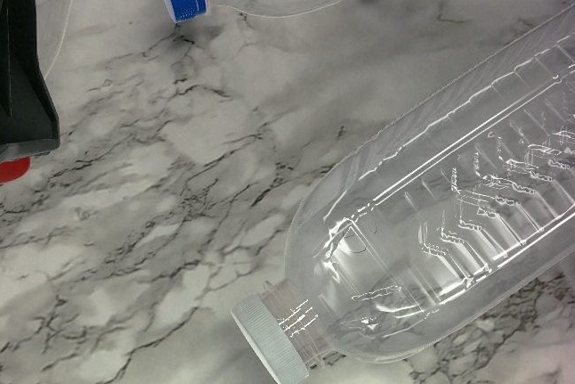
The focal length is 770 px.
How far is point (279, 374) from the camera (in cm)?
29.6
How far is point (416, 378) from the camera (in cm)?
34.3
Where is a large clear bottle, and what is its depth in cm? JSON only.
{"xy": [500, 168], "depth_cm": 29.1}
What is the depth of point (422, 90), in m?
0.39
